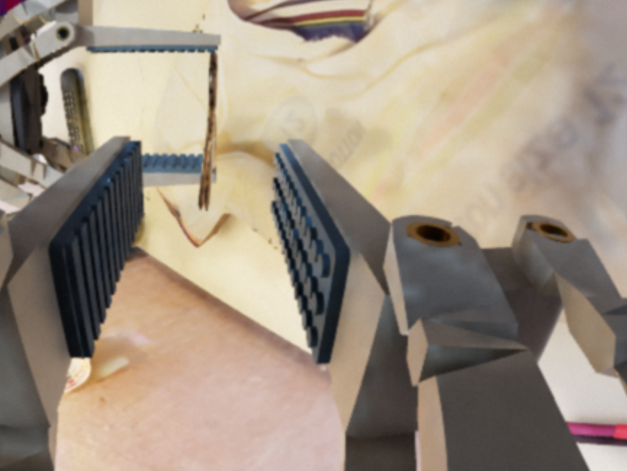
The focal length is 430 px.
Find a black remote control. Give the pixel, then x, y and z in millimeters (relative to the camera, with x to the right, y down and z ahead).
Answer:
(80, 130), at (-318, -143, 517)

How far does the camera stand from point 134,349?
0.382 metres

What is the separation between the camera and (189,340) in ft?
1.345

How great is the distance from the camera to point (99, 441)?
28.0 centimetres

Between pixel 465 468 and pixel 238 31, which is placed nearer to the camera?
pixel 465 468

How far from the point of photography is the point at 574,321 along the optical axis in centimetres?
3.7

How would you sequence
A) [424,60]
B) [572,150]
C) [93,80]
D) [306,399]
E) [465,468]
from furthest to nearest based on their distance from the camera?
[93,80], [306,399], [424,60], [572,150], [465,468]

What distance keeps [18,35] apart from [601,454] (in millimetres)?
457

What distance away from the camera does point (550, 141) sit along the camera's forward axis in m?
0.202

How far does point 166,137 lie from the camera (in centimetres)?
42.2

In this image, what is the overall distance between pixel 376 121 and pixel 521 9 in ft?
0.395

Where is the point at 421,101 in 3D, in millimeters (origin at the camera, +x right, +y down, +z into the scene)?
(66, -77, 241)

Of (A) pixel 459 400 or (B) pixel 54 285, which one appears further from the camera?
(B) pixel 54 285

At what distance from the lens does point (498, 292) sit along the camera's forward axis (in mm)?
35

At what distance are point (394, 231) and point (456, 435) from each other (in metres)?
0.026

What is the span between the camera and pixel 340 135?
0.311 metres

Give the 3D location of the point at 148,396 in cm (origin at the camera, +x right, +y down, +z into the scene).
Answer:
(-13.6, 14.2, 33.5)
